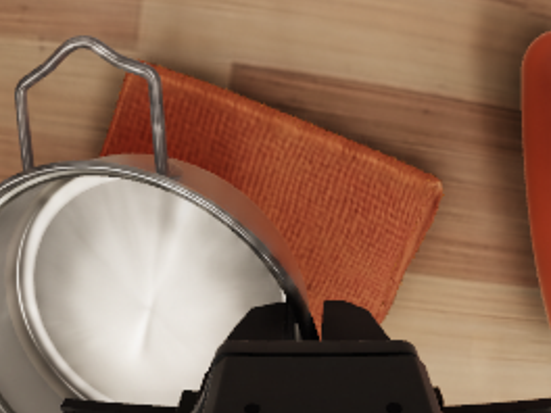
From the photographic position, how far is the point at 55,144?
18.7 cm

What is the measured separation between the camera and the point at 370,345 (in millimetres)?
73

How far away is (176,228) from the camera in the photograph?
0.154 meters

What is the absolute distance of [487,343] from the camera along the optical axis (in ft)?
0.656

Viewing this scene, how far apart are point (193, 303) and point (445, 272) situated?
87 mm

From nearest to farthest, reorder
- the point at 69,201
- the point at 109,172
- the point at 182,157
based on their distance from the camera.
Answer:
the point at 109,172 → the point at 69,201 → the point at 182,157

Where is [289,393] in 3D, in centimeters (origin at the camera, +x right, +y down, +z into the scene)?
(0.1, 2.1, 6.4)

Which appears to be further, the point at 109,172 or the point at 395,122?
the point at 395,122

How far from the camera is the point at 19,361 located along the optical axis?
0.162 metres

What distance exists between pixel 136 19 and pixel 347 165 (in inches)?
3.16

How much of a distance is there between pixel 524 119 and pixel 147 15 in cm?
12.1

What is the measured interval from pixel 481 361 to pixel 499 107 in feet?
0.308

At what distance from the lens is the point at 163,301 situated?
161mm

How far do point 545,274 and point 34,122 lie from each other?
17.5 cm

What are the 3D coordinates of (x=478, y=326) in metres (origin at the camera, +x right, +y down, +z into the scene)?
(0.073, 0.044, 0.198)

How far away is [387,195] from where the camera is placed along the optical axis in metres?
0.175

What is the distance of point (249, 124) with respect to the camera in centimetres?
17.2

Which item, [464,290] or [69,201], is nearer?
[69,201]

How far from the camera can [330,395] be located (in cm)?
6.3

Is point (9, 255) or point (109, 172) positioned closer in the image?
point (109, 172)

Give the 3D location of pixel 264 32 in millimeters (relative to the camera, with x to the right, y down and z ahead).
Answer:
(-4, -53, 173)

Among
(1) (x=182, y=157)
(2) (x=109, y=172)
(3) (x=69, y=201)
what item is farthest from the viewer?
(1) (x=182, y=157)

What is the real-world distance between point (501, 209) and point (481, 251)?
0.053ft
